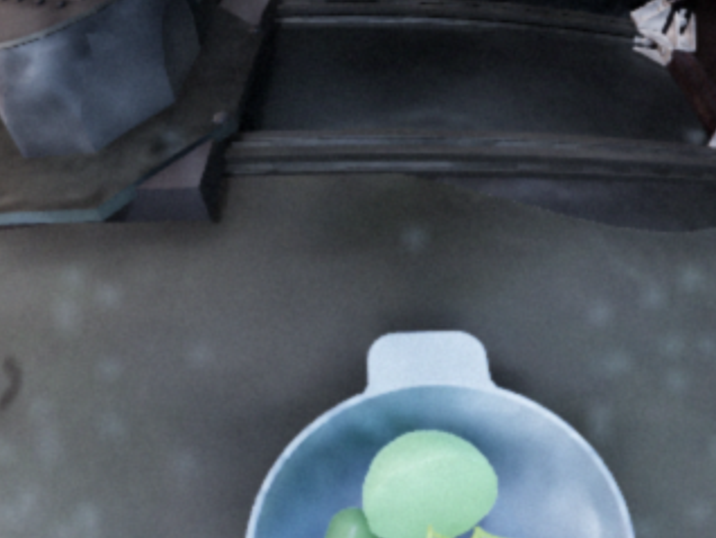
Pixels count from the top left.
Depth comparison of the point at (336, 487) and the point at (444, 151): the farther is the point at (444, 151).
The Euclidean distance from the point at (120, 127) to the point at (710, 228) measures 346 millimetres.
In this photo, of the point at (120, 127) and the point at (417, 61), the one closer to the camera is the point at (120, 127).
From the viewpoint of this photo, the point at (710, 228) is 262 millimetres away.
The point at (332, 361) lies at roughly 228 millimetres from the camera.
The actual distance between the point at (332, 361) and the point at (327, 323) is close to 19 millimetres.
The image puts the point at (327, 323) at a depth of 238 millimetres.
